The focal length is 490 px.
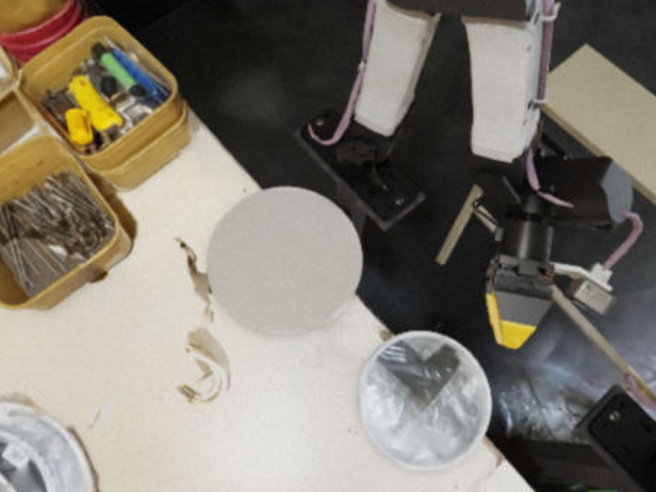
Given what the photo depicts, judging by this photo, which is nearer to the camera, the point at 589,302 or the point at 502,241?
the point at 589,302

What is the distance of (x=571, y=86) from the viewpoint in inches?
47.06

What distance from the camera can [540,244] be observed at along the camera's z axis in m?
0.56

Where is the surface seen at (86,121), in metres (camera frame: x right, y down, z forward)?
(-0.315, -0.162, 0.630)

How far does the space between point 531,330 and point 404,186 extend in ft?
0.92

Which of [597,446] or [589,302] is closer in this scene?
[589,302]

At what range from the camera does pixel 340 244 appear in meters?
0.67

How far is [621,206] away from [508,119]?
164mm

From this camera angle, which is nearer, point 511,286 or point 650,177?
point 511,286

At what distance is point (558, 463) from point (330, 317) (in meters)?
0.49

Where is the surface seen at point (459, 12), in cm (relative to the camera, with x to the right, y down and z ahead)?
(9.9, -17.6, 36.6)

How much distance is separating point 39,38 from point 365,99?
456mm

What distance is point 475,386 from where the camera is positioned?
619 millimetres

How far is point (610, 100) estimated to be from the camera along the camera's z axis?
1182 mm

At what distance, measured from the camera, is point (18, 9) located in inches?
24.04

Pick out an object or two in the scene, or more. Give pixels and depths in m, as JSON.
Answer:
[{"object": "round silver-grey disc", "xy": [417, 398], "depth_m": 0.614}, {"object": "light grey disc", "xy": [293, 275], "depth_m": 0.657}]

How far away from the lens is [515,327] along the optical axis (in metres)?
0.53

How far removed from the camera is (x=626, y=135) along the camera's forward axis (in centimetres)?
114.8
